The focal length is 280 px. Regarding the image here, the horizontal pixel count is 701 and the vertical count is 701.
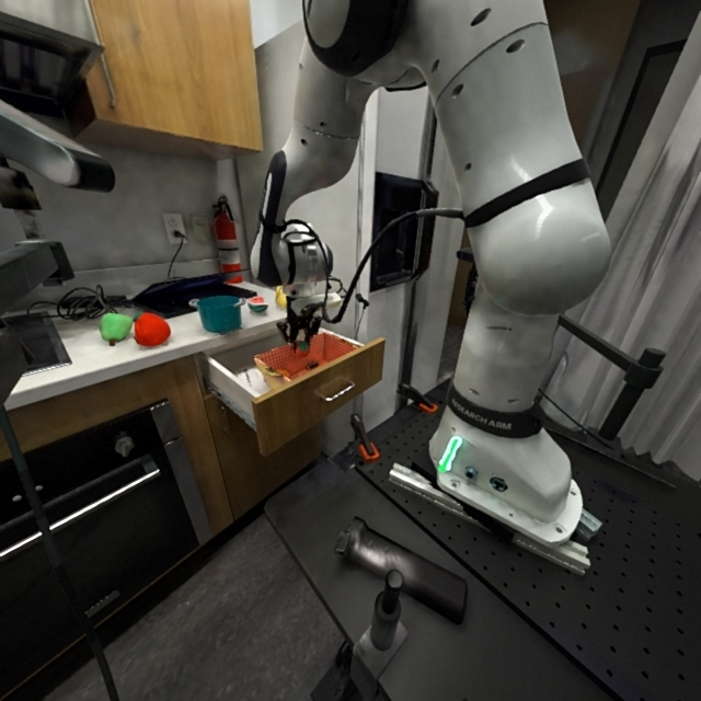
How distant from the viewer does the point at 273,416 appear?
60.8cm

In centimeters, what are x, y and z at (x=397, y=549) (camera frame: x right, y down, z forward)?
(6.1, 26.1, 36.3)

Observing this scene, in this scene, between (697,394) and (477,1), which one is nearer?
(477,1)

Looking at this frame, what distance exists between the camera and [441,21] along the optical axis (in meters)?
0.258

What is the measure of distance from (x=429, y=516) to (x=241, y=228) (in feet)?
4.603

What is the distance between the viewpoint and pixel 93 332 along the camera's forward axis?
2.484 ft

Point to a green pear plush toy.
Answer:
(115,326)

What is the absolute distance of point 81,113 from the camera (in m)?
0.725

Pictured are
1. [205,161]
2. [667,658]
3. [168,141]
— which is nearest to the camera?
[667,658]

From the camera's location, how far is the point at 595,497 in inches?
18.14

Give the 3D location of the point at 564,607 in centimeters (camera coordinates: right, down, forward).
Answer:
(25.5, 30.6, 32.9)

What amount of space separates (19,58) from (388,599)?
3.902 ft

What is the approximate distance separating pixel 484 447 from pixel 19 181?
570 mm

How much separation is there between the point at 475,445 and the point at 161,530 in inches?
37.03

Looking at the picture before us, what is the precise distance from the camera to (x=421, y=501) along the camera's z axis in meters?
0.447

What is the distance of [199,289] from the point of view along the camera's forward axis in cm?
111.2

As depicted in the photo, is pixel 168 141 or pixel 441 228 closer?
pixel 168 141

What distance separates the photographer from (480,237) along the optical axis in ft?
0.934

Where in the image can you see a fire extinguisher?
(226,251)
